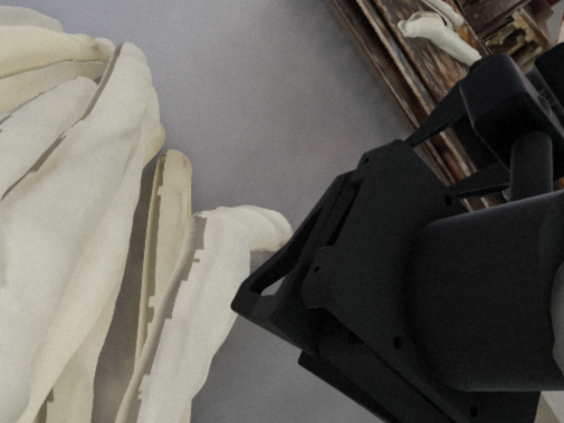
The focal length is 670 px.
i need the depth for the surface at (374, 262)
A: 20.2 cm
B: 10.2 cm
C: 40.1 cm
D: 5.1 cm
A
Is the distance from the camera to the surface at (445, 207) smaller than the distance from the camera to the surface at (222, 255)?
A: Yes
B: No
A
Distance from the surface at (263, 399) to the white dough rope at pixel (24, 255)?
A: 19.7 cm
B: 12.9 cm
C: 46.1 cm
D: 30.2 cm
A
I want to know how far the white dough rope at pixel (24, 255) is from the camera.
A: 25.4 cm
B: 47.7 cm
A
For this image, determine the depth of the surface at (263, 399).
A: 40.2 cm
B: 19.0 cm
A
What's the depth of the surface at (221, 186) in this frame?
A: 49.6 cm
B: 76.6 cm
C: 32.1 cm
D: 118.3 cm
A
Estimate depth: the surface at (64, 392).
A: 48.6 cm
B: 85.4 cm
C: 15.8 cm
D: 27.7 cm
D
